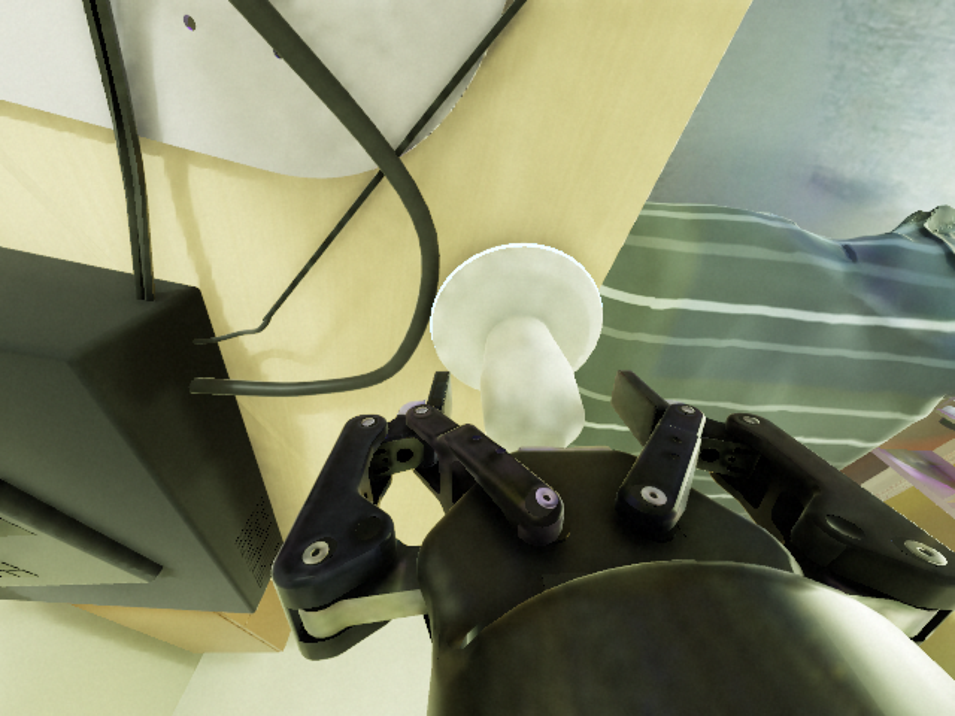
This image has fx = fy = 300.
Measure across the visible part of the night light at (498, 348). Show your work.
True span: about 11.6 cm
Edges: (435, 348), (593, 348)
Span in the image = 593 - 435 = 158 px
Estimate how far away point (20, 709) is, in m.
0.927
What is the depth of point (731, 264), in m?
0.825
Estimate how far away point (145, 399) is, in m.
0.193
